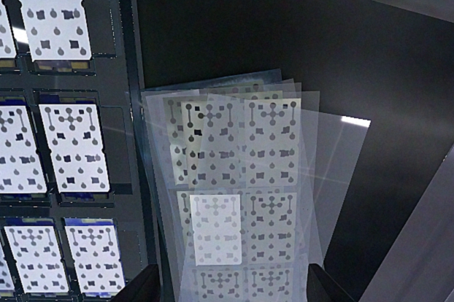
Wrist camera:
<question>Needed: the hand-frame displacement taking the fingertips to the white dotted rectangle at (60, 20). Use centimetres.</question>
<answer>12.3 to the left, 10.0 up, 11.3 forward</answer>
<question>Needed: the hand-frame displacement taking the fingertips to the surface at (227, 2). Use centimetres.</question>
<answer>0.6 to the left, 11.4 up, 12.6 forward</answer>
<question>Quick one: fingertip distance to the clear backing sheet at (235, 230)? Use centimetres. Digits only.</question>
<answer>13.3</answer>
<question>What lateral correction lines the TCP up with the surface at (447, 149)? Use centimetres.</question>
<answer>18.4 to the right</answer>
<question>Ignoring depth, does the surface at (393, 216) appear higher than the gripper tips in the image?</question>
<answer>yes</answer>
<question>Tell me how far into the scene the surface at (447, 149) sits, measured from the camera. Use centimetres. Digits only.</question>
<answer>20.7</answer>
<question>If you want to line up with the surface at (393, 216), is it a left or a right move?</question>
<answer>right</answer>
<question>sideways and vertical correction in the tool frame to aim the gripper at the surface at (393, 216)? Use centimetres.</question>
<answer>14.9 to the right, 7.2 down</answer>
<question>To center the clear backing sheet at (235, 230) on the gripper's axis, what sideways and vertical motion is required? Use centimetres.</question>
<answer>0.1 to the left, 7.5 down</answer>
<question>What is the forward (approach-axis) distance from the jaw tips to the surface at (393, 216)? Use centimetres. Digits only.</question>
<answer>12.7</answer>
